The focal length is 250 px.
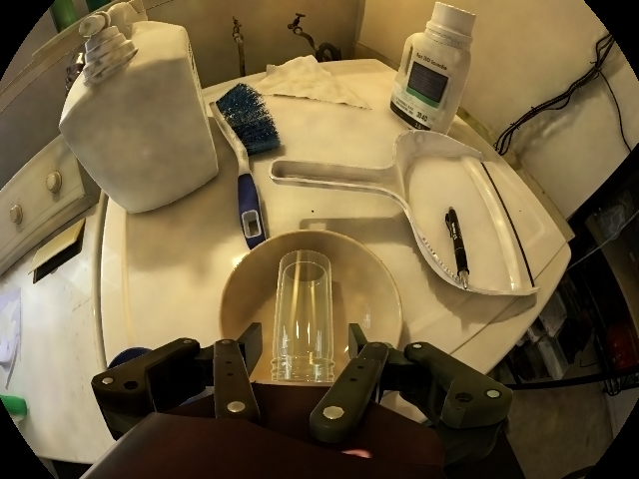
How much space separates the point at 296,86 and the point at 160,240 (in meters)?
0.381

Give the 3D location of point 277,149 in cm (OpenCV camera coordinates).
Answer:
(-6.2, -13.1, 33.7)

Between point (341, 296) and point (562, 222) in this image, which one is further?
point (562, 222)

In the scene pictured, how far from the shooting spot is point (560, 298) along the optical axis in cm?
65.1

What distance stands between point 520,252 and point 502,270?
0.047 meters

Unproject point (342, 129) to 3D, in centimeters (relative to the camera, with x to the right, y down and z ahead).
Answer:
(3.7, -17.6, 36.5)

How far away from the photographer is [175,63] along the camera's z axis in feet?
0.514

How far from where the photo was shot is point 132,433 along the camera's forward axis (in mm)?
20

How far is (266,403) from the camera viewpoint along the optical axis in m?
0.063

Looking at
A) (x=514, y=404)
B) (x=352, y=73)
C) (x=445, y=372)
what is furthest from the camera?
(x=514, y=404)

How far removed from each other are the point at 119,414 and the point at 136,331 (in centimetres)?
21.2

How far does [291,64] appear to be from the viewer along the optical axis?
1.488 ft

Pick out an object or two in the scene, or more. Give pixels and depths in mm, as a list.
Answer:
- black pen [457, 250]: 205 mm
- clear container [309, 352]: 147 mm
- large white detergent jug [135, 146]: 189 mm
- white detergent bottle [427, 98]: 305 mm
- crumpled white cloth [287, 79]: 448 mm
- white dustpan [502, 265]: 245 mm

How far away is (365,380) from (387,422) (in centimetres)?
1.6

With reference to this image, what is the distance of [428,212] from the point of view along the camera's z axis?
0.927ft

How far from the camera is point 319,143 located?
0.345 metres

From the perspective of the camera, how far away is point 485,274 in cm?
24.0

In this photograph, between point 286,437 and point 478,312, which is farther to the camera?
point 478,312
